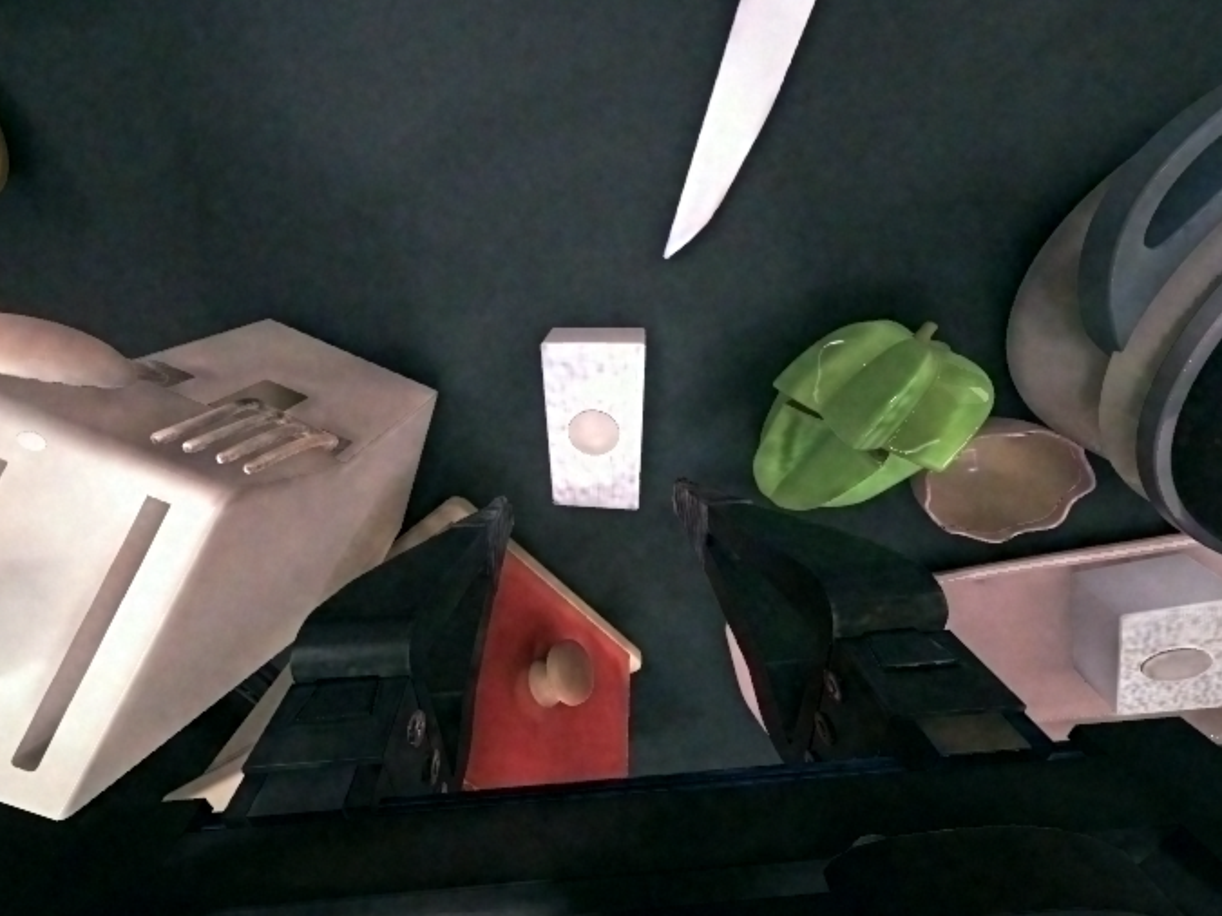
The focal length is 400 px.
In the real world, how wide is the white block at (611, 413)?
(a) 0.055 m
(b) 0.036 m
b
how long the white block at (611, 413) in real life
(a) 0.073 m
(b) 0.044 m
a
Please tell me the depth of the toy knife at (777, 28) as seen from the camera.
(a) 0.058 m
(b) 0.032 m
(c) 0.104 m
c
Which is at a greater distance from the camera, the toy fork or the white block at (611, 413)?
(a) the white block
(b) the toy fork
a
